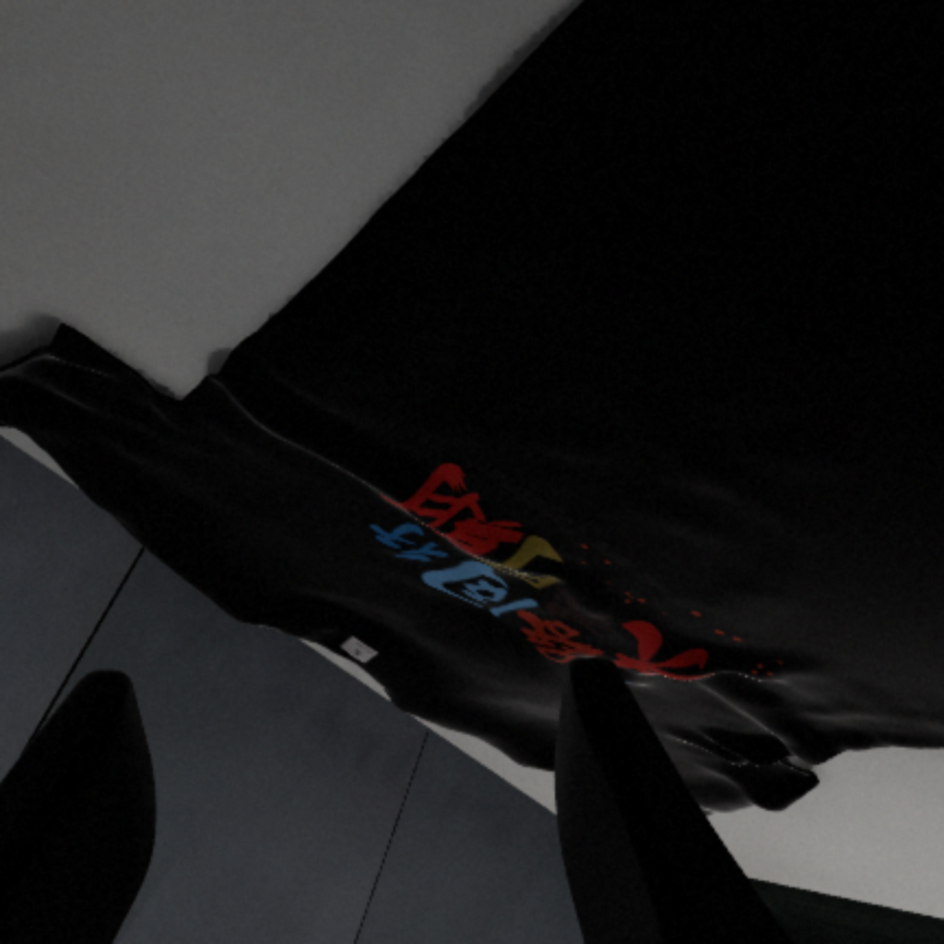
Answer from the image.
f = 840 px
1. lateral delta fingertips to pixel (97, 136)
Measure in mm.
Left by 105 mm
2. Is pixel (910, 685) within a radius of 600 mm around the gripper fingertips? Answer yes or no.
Yes
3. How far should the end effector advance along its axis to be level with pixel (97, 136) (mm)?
242 mm
